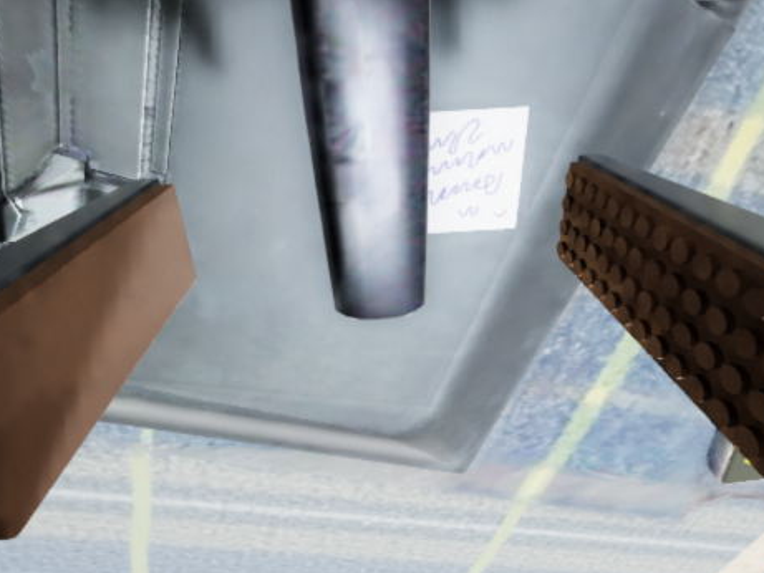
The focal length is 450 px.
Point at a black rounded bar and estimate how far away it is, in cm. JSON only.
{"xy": [347, 67], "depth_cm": 14.5}
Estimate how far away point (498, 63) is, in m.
0.166
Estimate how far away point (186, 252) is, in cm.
8.6
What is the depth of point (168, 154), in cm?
17.3
